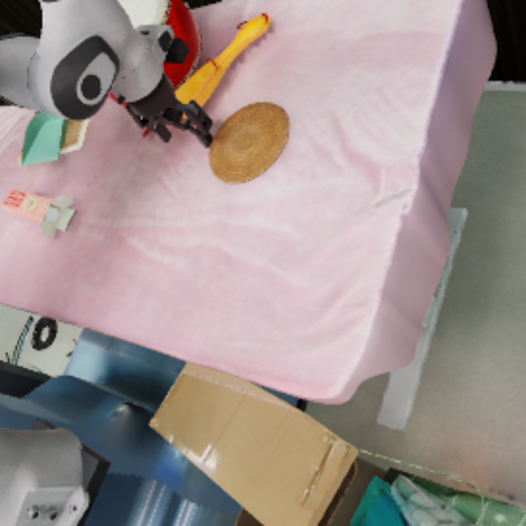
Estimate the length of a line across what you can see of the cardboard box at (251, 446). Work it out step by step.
Real size: about 19.6 cm
Edge pixels: (223, 489), (282, 401)
Size in the image = sqrt((282 - 223)^2 + (489 - 401)^2) = 106 px
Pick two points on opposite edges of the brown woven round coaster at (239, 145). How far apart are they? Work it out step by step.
Real size: about 15.3 cm
Edge pixels: (215, 175), (282, 108)
Size in the image = sqrt((282 - 215)^2 + (175 - 108)^2) = 95 px
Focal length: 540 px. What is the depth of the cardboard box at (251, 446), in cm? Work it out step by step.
Distance = focal length * real size / size in the image = 540 * 19.6 / 106 = 99.8 cm
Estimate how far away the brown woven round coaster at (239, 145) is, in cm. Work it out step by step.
Distance = focal length * real size / size in the image = 540 * 15.3 / 95 = 87.0 cm
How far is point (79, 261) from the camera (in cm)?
100.4
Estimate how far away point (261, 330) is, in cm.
73.4
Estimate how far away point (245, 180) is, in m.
0.852
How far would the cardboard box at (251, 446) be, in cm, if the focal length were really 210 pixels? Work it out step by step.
Distance = focal length * real size / size in the image = 210 * 19.6 / 106 = 38.8 cm
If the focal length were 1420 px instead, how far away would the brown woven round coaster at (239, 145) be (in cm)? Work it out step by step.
Distance = focal length * real size / size in the image = 1420 * 15.3 / 95 = 228.7 cm
